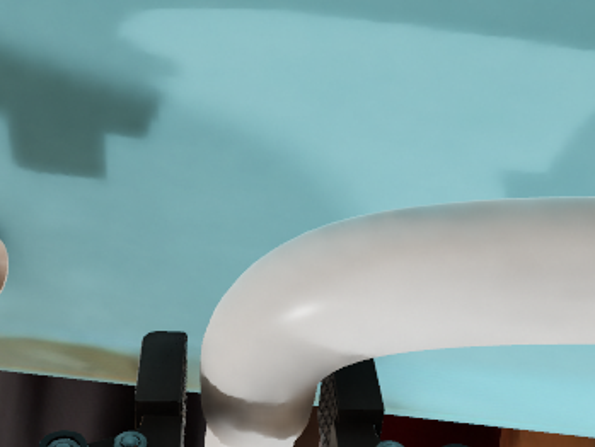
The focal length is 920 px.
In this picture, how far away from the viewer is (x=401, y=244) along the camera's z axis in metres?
0.124

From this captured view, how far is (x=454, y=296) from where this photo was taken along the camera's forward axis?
0.401 feet

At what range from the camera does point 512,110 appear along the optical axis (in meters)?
0.191

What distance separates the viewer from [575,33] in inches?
6.77

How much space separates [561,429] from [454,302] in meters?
0.215

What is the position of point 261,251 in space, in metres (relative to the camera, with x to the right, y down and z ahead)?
(-0.010, 0.008, 0.252)

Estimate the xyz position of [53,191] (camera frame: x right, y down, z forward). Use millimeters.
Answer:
(-65, -8, 242)

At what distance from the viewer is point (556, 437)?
0.458 m

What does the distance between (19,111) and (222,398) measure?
0.335ft

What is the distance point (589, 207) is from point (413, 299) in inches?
1.05

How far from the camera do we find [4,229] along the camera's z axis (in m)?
0.263

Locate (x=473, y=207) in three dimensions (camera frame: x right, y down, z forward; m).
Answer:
(0.024, -0.002, 0.128)

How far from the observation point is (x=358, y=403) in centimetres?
15.1

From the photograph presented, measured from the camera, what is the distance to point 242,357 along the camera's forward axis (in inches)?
5.39

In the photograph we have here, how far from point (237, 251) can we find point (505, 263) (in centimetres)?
13.9

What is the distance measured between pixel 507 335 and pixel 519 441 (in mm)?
372

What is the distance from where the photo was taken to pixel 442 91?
18.9cm
